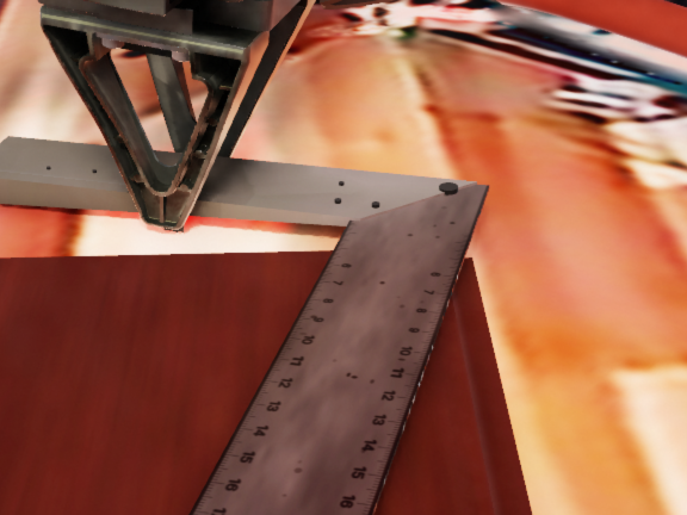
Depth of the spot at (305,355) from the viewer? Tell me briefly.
Roughly 31.9 cm.
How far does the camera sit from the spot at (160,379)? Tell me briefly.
31.7 cm or so.
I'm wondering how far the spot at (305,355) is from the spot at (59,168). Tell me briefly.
Approximately 14.0 cm.
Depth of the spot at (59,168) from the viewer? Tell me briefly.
It's 41.6 cm away.
